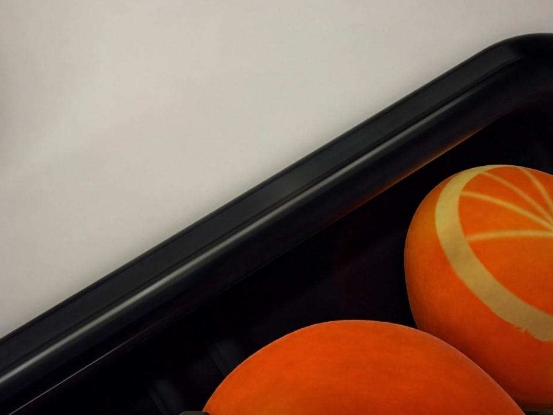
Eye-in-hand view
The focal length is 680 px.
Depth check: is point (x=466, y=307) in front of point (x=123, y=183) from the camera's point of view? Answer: Yep
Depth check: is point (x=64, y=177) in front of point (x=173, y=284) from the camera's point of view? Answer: Nope
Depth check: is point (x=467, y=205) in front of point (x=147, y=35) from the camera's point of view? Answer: Yep
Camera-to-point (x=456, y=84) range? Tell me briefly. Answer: Roughly 6.2 inches from the viewpoint.
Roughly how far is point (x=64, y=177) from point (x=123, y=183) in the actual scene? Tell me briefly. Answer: Roughly 0.6 inches.
